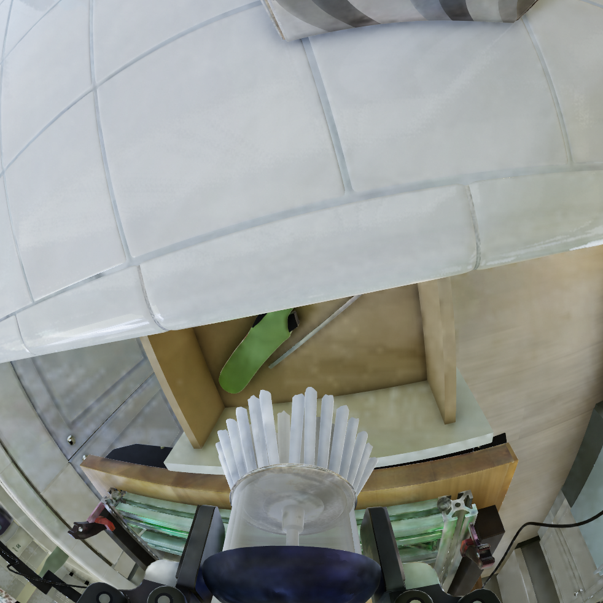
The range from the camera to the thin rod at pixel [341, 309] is 30.7 cm.
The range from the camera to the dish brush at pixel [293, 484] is 8.9 cm.
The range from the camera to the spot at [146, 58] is 10.2 cm.
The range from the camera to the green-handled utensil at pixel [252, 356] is 31.9 cm.
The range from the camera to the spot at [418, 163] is 10.7 cm.
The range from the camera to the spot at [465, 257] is 11.4 cm.
